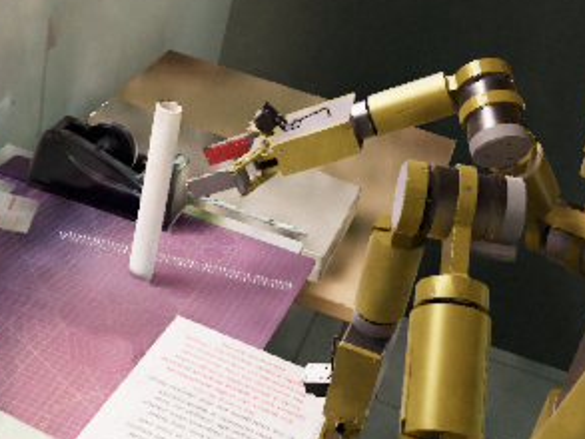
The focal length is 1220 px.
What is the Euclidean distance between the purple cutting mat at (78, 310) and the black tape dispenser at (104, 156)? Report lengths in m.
0.27 m
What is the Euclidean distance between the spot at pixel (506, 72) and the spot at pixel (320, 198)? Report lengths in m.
0.59 m
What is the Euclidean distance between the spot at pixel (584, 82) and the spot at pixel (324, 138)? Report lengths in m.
1.49 m
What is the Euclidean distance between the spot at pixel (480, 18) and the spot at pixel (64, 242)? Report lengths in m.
1.44 m
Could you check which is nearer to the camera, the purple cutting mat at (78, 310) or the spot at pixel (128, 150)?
The purple cutting mat at (78, 310)
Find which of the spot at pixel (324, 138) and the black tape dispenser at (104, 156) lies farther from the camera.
The black tape dispenser at (104, 156)
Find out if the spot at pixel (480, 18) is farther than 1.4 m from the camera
Yes
